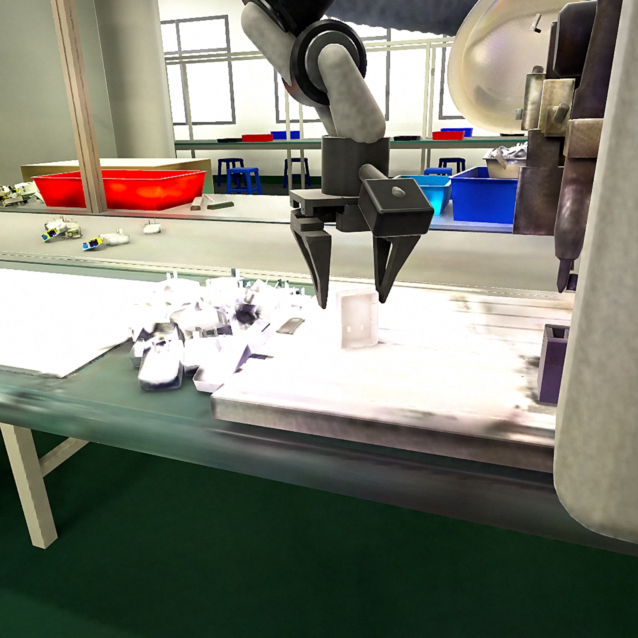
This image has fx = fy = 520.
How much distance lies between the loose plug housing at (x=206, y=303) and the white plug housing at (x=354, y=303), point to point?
8.4 inches.

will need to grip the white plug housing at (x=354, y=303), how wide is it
1.5 inches.

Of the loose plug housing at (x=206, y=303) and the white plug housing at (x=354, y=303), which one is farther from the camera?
The loose plug housing.

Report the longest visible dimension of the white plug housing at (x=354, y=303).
2.2 inches.

